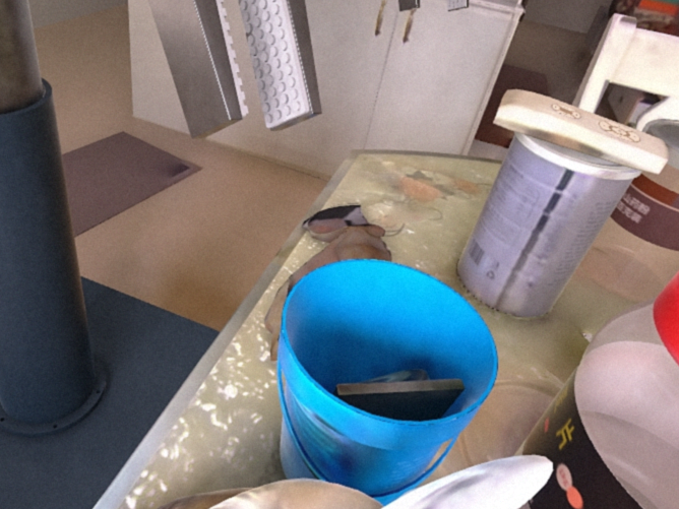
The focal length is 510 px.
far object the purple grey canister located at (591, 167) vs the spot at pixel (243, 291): spot at pixel (243, 291)
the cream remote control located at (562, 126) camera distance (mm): 410
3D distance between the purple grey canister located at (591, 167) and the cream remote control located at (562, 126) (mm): 40
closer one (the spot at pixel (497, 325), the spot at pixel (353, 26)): spot at pixel (497, 325)
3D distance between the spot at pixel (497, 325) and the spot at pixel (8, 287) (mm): 600
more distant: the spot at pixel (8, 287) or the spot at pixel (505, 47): spot at pixel (505, 47)
